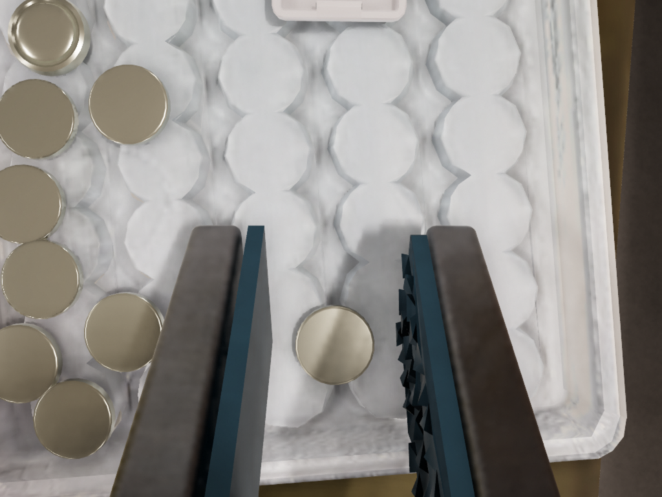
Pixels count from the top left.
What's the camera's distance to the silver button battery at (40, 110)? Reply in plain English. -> Estimated at 100mm.
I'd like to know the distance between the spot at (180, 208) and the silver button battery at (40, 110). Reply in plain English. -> Approximately 24mm.
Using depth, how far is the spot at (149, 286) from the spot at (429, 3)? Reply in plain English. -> Best guess: 60mm.
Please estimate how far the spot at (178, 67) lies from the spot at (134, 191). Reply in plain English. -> Approximately 19mm.
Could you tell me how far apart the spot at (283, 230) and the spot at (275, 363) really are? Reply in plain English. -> Around 20mm.
